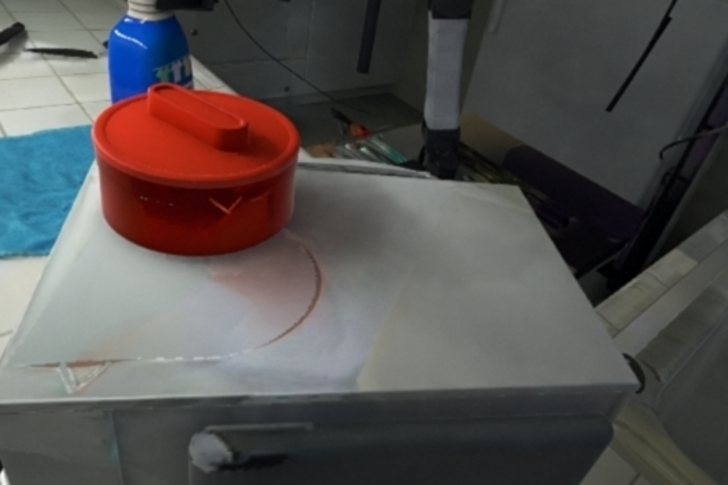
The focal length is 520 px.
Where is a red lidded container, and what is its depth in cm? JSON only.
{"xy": [233, 154], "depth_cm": 31.7}
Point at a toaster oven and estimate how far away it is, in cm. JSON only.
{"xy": [451, 320], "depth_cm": 32.1}
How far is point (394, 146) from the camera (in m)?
1.243
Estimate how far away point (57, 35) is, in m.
1.017
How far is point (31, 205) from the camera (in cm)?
60.4
